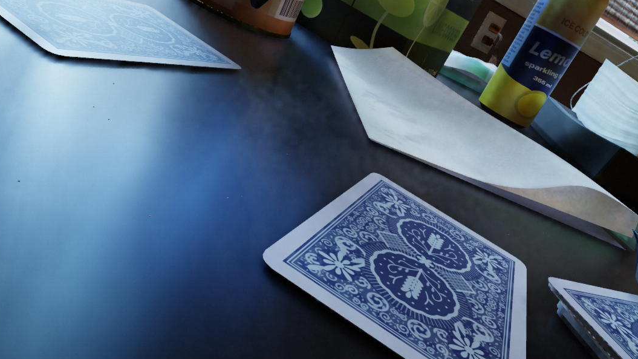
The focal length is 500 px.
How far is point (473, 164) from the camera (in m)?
0.255
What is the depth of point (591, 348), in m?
0.141
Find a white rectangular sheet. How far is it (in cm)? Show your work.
Location: (401, 126)
Endpoints: (338, 64), (607, 242)
Span in the image = sqrt((607 - 338)**2 + (242 - 64)**2) = 323 px
Real span ~ 18.6 cm
Distance from the camera = focal length * real span / span in the image = 500 * 18.6 / 323 = 28.8 cm
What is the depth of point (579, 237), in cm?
25.0
